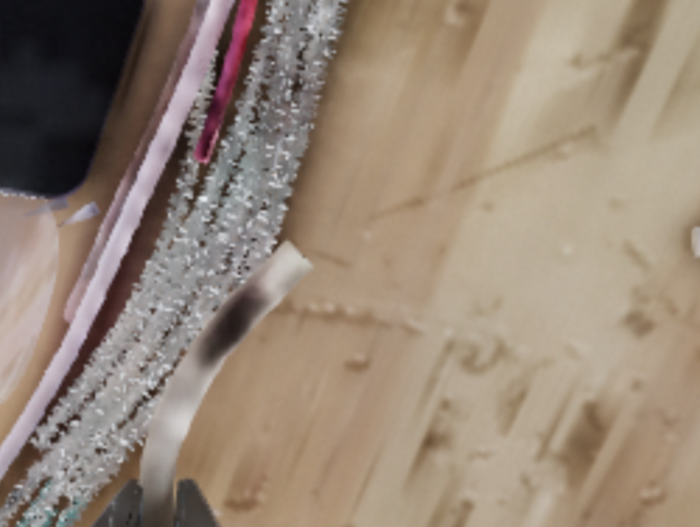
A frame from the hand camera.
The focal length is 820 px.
Q1. What distance separates the silver glitter tinsel strands at x=105, y=407 from point x=373, y=396?
A1. It comes to 8.1 centimetres.

Q2. Where along the depth axis is point x=1, y=416, counting from the camera?
A2. The camera is 26.4 centimetres from point x=1, y=416.

Q3. Distance between the pink pipe cleaner at x=91, y=304 and point x=1, y=416 please
A3. I'd say 5.9 centimetres.

Q4. depth of point x=382, y=40
A4. It's about 22.8 centimetres away.

Q5. I want to know how far the silver glitter tinsel strands at x=105, y=407 is from the camera.
A5. It's 24.2 centimetres away.

Q6. Compute the norm of the vector from point x=401, y=135 to point x=382, y=40.
A6. 2.6 centimetres

Q7. camera to the pink pipe cleaner at x=91, y=304 distance pls
A7. Depth: 24.3 centimetres.

